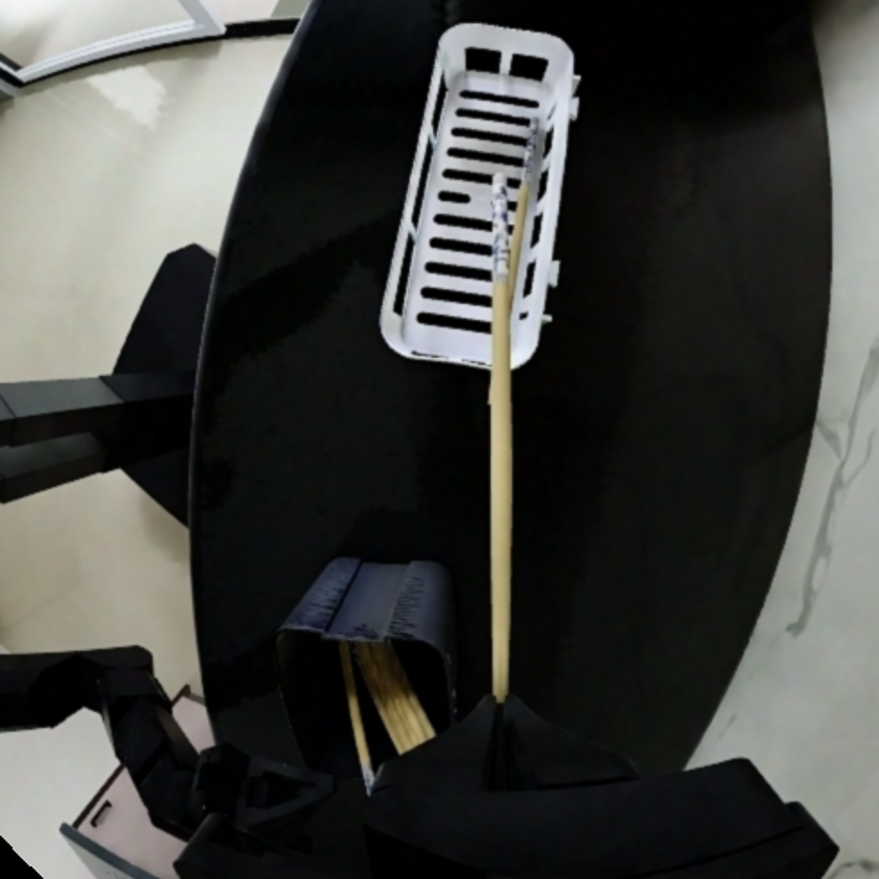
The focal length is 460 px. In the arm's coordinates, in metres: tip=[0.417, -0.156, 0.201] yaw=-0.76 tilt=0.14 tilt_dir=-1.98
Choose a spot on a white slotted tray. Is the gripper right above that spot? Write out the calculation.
White slotted tray: at (407, 338)
Spot straight below the gripper: (481, 510)
Error right in the picture ≈ -0.055 m
Error up in the picture ≈ 0.132 m
Picture right, in the arm's axes = (cos(yaw), sin(yaw)) = (cos(-0.76), sin(-0.76)) = (0.725, -0.689)
Picture up, in the arm's axes = (-sin(yaw), cos(yaw)) = (0.689, 0.725)
Move = error right × picture right + error up × picture up = -0.055 × (0.725, -0.689) + 0.132 × (0.689, 0.725) = (0.051, 0.134) m
Target = tip + move = (0.417, -0.156) + (0.051, 0.134) = (0.468, -0.022) m
Length of the move = √(0.051² + 0.134²) = 0.143 m
Lined up (within 0.02 m)? 0.143 ≥ 0.02, so no
